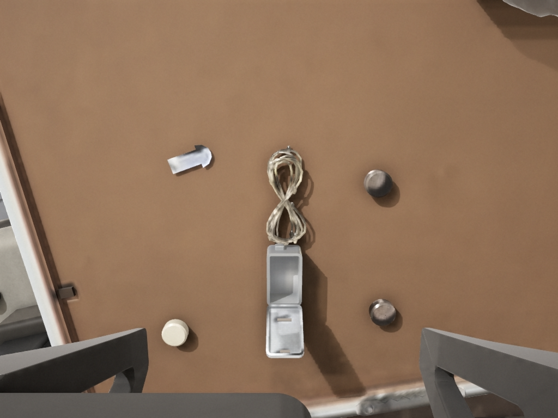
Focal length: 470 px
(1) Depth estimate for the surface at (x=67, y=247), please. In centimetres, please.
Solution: approximately 20.9 centimetres
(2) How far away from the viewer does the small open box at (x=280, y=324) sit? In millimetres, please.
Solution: approximately 197 millimetres
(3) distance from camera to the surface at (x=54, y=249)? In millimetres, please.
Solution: approximately 210 millimetres
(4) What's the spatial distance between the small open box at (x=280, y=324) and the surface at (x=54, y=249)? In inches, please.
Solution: approximately 4.2 inches
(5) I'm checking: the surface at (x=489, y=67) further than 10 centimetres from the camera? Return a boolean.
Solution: true
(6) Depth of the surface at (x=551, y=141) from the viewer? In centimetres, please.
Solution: approximately 20.0 centimetres
